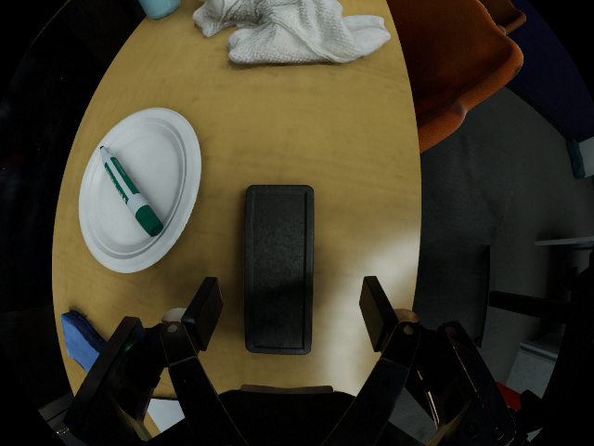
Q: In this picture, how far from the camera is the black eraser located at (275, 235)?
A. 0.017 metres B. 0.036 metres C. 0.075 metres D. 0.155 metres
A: D
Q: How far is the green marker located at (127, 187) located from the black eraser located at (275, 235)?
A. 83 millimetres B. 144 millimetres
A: B
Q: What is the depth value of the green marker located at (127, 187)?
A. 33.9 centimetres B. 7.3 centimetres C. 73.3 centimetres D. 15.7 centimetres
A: D
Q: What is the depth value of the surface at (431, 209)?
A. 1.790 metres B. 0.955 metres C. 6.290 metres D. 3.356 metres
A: B
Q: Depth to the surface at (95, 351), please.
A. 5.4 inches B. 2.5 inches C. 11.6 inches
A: A
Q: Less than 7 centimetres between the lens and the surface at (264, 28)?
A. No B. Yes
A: A
